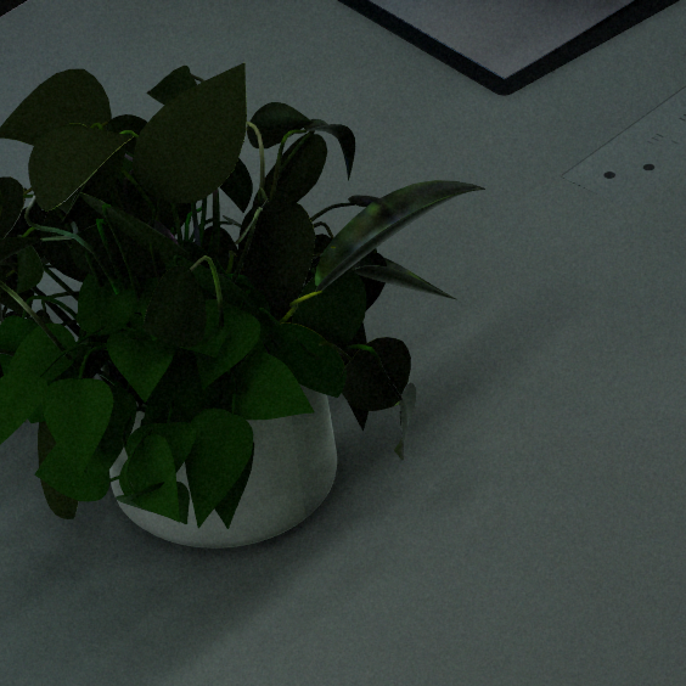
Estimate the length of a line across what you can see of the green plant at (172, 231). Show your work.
Physical size ≈ 31.3 cm
Edge pixels: (106, 493), (211, 78)
Size in pixels = √((211 - 106)² + (493 - 78)²) = 428 px
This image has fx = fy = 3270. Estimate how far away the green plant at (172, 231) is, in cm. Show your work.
Depth = focal length · physical size / size in pixels = 3270 · 31.3 / 428 = 239.1 cm
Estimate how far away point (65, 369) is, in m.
2.32
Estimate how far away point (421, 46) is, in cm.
292.4
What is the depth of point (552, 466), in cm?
247.6
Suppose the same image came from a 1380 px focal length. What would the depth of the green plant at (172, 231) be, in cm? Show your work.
Depth = focal length · physical size / size in pixels = 1380 · 31.3 / 428 = 100.9 cm
